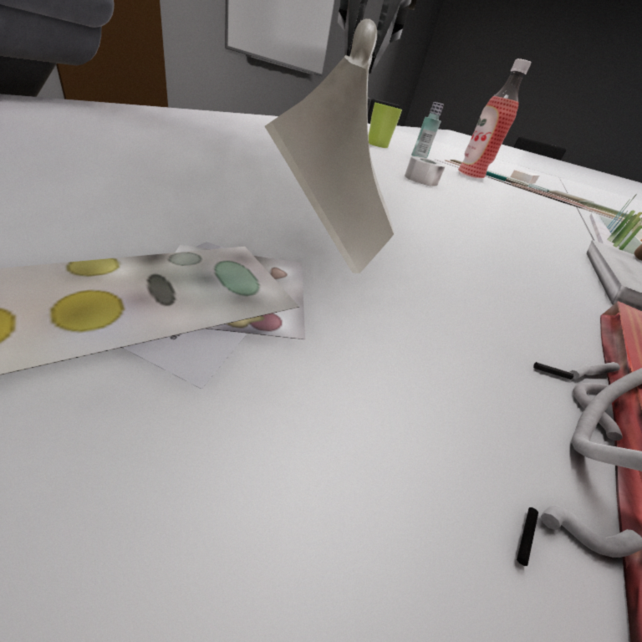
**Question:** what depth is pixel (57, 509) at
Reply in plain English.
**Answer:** Depth: 3.3 inches.

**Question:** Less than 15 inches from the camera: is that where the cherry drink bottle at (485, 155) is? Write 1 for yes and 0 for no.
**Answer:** 0

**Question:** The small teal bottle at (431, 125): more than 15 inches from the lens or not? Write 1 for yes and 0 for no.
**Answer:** 1

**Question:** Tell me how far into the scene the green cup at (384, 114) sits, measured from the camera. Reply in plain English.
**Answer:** About 30.4 inches from the camera.

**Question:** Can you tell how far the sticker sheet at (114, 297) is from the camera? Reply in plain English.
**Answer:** 5.6 inches, roughly.

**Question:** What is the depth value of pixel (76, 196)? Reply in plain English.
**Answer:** 9.1 inches.

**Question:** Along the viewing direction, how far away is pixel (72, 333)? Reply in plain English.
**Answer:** Depth: 4.8 inches.

